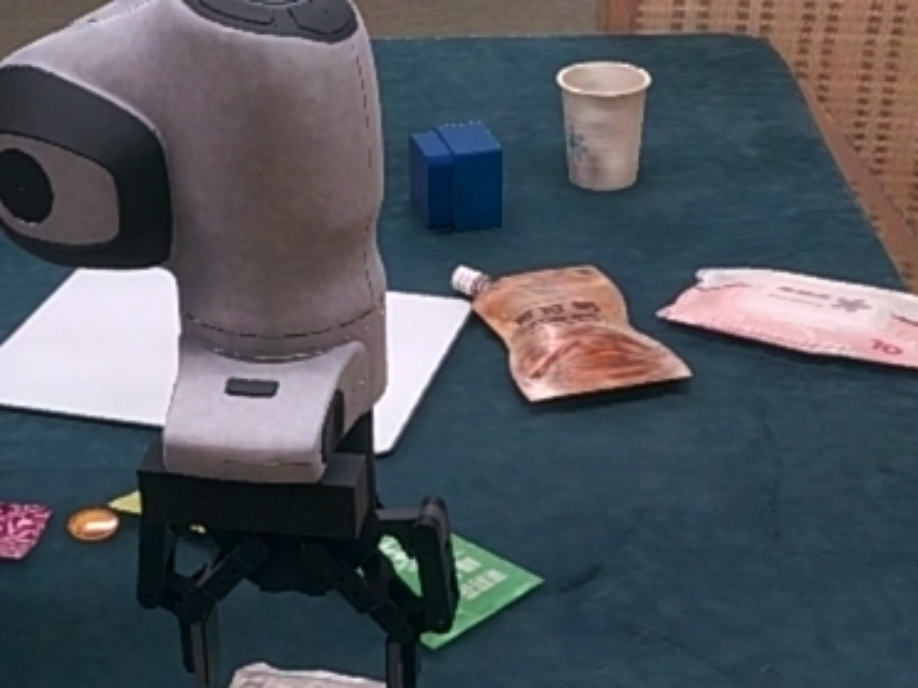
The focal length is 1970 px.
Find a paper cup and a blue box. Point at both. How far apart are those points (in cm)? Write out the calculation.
Paper cup: at (595, 105), depth ≈ 153.2 cm
Blue box: at (461, 162), depth ≈ 148.0 cm
Gap across the image ≈ 11.9 cm
Depth gap = 153.2 − 148.0 = 5.2 cm
Total distance = √(gap across the image² + depth gap²) = √(11.9² + 5.2²) = 13.0 cm
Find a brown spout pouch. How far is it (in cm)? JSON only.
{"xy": [557, 342], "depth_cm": 130.3}
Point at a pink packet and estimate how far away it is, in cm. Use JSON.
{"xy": [1, 520], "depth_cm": 116.7}
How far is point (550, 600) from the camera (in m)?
1.09
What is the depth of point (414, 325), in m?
1.37
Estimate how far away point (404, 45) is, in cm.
189.1
